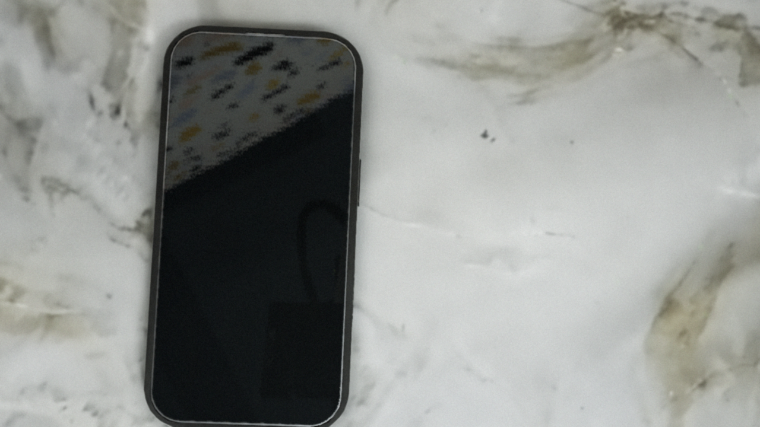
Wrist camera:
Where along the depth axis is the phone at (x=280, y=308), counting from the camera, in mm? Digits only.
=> 194
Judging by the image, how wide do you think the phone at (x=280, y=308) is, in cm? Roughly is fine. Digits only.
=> 7
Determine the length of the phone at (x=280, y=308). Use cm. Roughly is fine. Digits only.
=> 15
